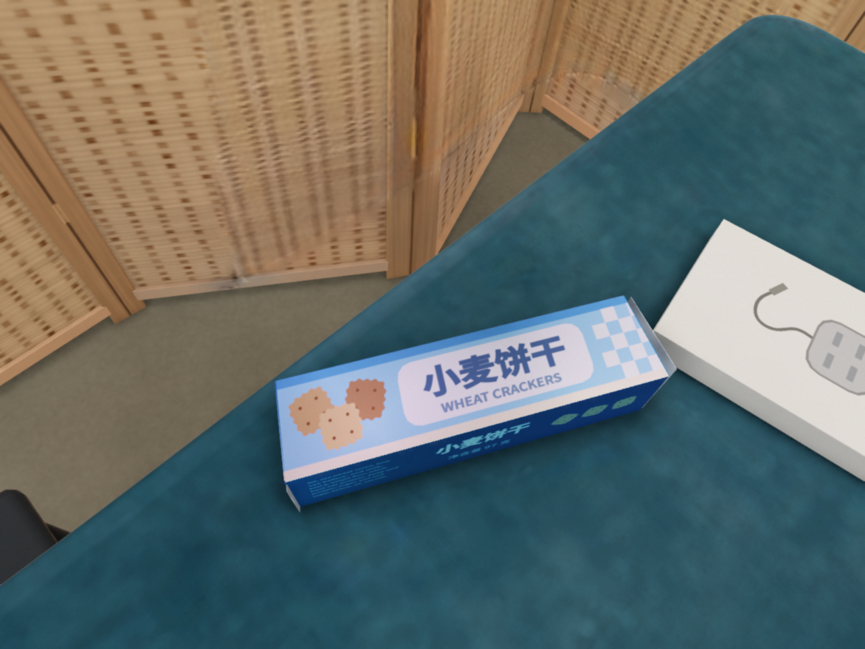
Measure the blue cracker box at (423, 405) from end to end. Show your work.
Real span ~ 21.2 cm
Edge pixels: (281, 448), (656, 336)
Span in the image = sqrt((656 - 281)**2 + (448 - 336)**2) = 391 px
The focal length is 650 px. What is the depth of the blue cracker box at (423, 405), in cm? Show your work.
Distance = focal length * real span / span in the image = 650 * 21.2 / 391 = 35.2 cm
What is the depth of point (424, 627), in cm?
33.3
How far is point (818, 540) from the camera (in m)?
0.366
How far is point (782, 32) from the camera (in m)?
0.590
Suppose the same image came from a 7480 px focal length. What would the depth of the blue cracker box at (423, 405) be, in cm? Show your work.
Distance = focal length * real span / span in the image = 7480 * 21.2 / 391 = 405.6 cm
